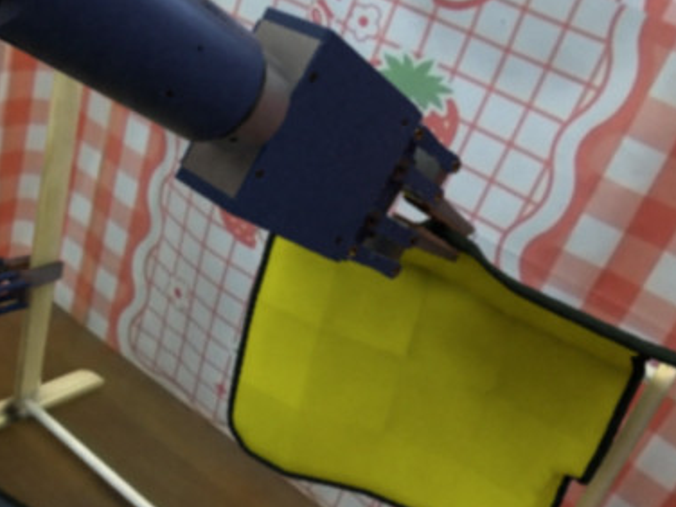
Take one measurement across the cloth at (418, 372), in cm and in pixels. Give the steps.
Actual size ~ 28.2 cm
Edges: (248, 302), (607, 451)
Size in pixels = sqrt((607 - 248)**2 + (451 - 302)**2) = 389 px
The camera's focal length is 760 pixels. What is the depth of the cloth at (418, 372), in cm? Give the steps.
Distance = focal length * actual size / size in pixels = 760 * 28.2 / 389 = 55.1 cm
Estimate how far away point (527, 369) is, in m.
0.518
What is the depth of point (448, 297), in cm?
53.0
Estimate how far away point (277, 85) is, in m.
0.288
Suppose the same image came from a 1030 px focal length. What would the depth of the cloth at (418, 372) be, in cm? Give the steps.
Distance = focal length * actual size / size in pixels = 1030 * 28.2 / 389 = 74.7 cm
